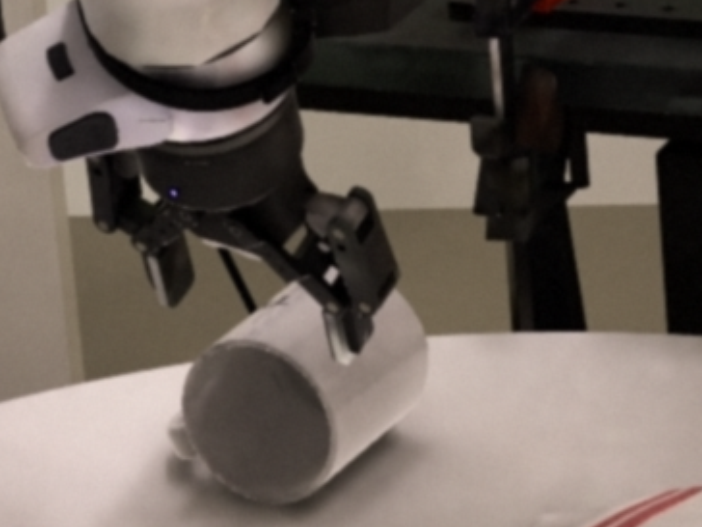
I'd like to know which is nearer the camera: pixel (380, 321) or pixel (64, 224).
pixel (380, 321)
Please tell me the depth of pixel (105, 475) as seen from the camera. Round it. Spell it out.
two hundred seventy-nine centimetres
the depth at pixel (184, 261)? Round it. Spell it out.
two hundred seventy-one centimetres
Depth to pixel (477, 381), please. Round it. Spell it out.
two hundred eighty-six centimetres
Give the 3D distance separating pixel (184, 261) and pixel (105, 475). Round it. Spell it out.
thirteen centimetres
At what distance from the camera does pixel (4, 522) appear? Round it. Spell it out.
two hundred seventy-five centimetres
